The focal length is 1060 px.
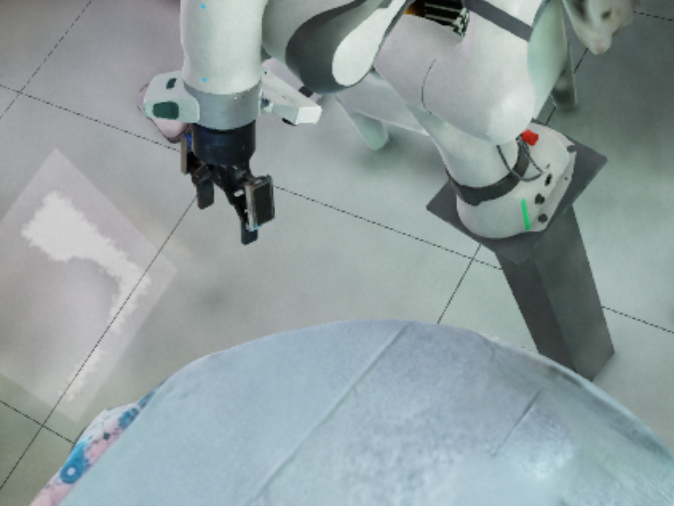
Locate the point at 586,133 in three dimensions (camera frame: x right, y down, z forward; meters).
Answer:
(0.612, -0.293, 2.564)

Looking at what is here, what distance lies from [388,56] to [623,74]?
1.373 m

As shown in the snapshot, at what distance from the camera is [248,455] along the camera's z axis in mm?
1627

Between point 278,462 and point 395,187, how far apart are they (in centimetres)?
119.4

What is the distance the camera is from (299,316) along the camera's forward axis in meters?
2.589

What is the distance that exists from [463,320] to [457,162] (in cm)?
98.6

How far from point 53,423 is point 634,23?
177.2 cm

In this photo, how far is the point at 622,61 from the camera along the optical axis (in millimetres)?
2630

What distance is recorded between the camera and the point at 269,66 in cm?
298.0

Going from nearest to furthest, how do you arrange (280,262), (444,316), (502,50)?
(502,50) < (444,316) < (280,262)

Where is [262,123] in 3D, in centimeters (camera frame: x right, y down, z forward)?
(-20.3, -35.6, 292.2)

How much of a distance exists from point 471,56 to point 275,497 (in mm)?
703

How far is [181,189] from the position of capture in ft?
9.531

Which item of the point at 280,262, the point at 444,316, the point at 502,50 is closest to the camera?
the point at 502,50

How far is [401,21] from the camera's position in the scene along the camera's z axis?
1.425 meters

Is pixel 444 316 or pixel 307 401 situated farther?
pixel 444 316

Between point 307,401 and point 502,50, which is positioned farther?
point 307,401

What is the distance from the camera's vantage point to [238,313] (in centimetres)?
265.1

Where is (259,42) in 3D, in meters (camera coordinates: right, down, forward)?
(-0.085, -0.231, 1.161)

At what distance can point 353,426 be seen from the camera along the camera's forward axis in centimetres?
159.1

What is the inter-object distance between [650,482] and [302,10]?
779 millimetres

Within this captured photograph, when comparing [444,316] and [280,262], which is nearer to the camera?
[444,316]

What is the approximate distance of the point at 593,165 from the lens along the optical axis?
165.3 centimetres
